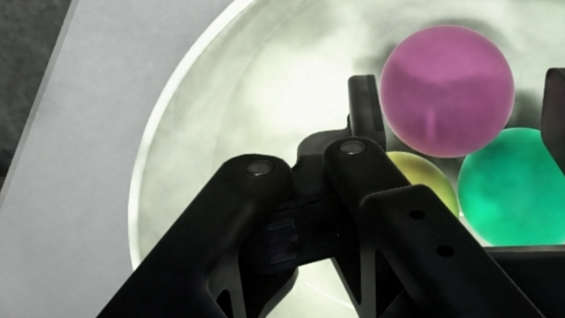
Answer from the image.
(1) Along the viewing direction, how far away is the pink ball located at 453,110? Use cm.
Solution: It's roughly 16.7 cm from the lens.
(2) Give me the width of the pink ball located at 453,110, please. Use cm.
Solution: 3.8 cm
